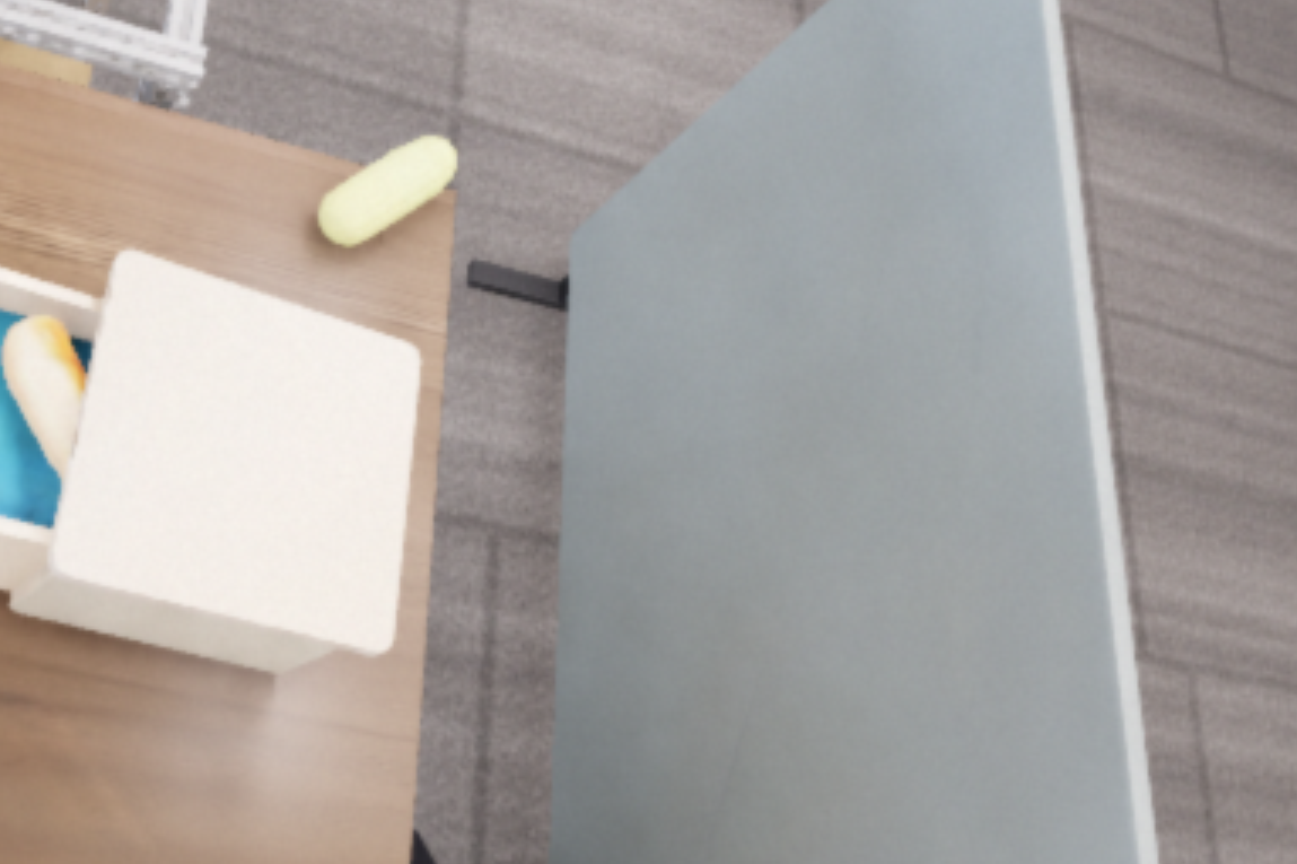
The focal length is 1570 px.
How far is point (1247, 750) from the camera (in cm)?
202.5
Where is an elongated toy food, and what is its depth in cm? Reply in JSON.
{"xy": [49, 354], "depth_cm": 67.3}
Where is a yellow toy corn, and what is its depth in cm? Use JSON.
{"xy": [374, 211], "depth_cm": 85.6}
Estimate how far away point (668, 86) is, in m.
2.01
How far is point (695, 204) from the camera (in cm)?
154.2
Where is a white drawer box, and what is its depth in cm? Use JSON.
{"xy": [306, 479], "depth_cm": 69.7}
